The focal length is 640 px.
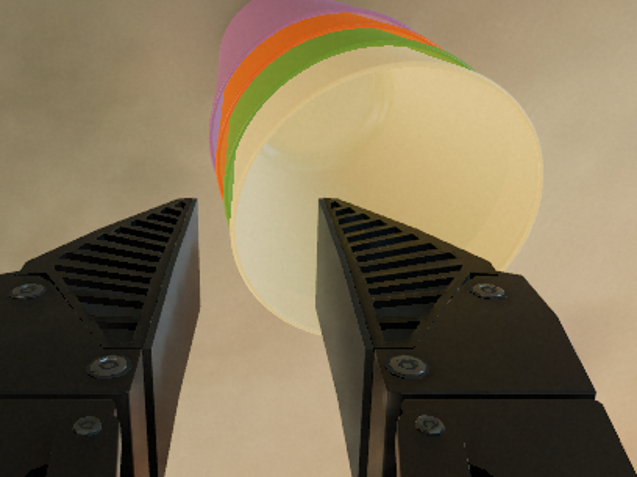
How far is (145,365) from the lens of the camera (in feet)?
0.27

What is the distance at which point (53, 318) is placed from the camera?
88 millimetres

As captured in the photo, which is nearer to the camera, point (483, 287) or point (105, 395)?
point (105, 395)

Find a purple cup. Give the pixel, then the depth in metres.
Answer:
(288, 7), 0.201 metres

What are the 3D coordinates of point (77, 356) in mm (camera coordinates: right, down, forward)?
(-30, 15, 79)

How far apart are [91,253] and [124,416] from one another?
4.4cm

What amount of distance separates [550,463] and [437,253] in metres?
0.05

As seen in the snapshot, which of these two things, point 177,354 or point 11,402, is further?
point 177,354

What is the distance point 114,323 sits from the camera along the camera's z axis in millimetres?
88

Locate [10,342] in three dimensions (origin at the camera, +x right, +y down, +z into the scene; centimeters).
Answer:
(-4.0, 1.4, 8.1)

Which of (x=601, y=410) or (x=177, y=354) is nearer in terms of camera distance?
(x=601, y=410)

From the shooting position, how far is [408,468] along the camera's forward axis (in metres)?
0.06

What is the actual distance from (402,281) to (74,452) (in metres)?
0.06

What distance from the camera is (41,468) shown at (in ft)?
0.20

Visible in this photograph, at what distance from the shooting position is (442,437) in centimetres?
6.7

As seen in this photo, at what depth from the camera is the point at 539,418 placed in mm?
72

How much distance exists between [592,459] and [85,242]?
0.09 metres

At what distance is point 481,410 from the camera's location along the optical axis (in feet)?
0.24
